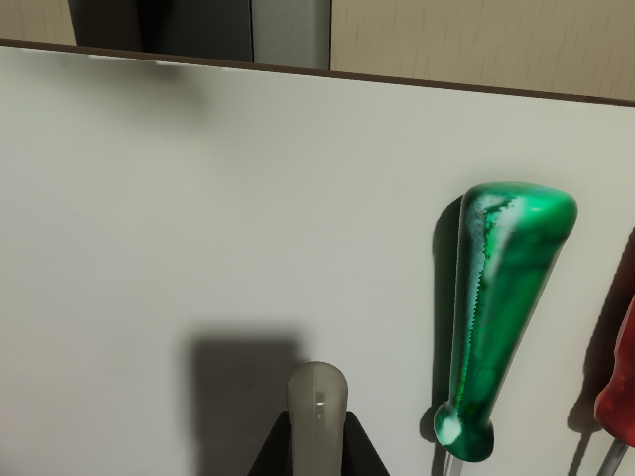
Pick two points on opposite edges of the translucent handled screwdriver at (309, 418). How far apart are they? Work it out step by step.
Real span ~ 1.4 cm
Edges: (288, 418), (346, 418)
Span in pixels = 346 - 288 = 58 px
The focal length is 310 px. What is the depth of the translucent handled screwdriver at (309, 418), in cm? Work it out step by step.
Depth = focal length * real span / span in pixels = 310 * 1.4 / 58 = 7.5 cm
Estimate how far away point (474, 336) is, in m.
0.091
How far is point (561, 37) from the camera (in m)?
0.724
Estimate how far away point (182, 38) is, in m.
0.549
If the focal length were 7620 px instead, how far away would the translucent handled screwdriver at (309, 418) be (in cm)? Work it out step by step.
Depth = focal length * real span / span in pixels = 7620 * 1.4 / 58 = 183.9 cm
